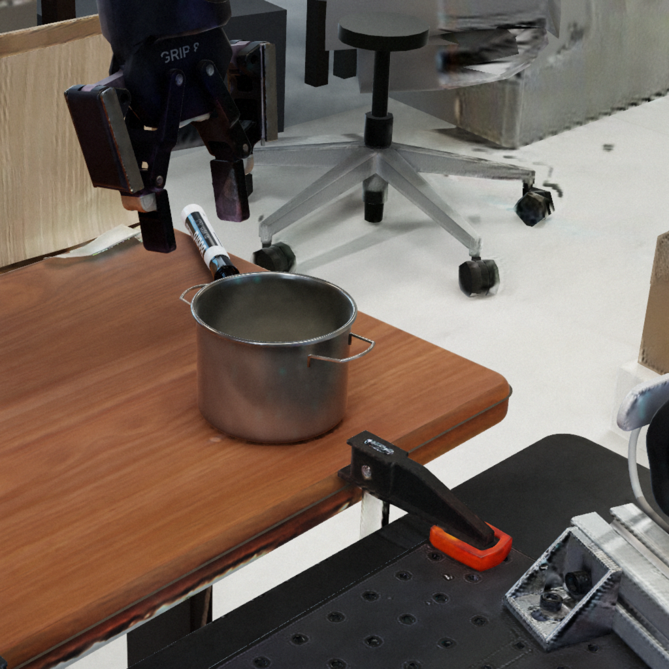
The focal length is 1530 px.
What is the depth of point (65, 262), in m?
1.100
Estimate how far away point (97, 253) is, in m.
1.104
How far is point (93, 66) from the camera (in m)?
1.088
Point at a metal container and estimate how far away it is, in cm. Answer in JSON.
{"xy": [287, 392], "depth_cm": 87.0}
